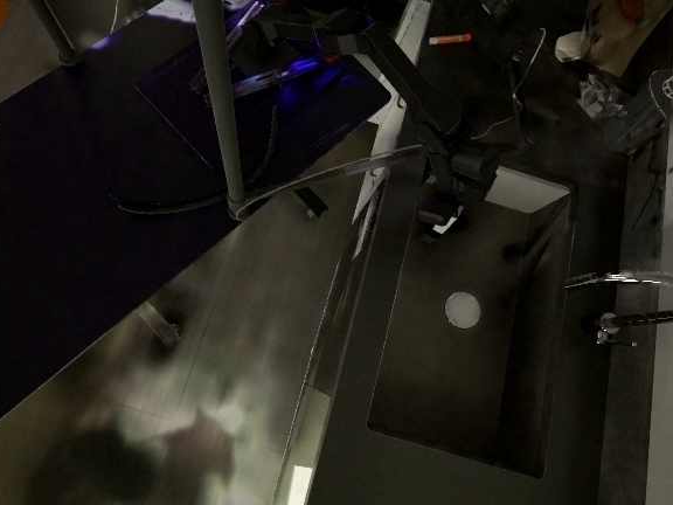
what is distance of the spot at pixel (512, 457) to the camera
In centimetres, please.
About 112.0 centimeters
what is distance of the spot at pixel (663, 168) to the camera
In centimetres, please.
About 111.5 centimeters
what is distance of the spot at pixel (631, 68) to the camera
In centimetres, please.
About 131.7 centimeters
what is distance of the spot at pixel (460, 11) to the camera
In centimetres, please.
About 127.0 centimeters
what is distance of the spot at pixel (201, 202) to the camera
In centimetres, please.
About 99.9 centimeters
what is distance of the spot at pixel (455, 152) to the camera
In centimetres, please.
About 78.5 centimeters
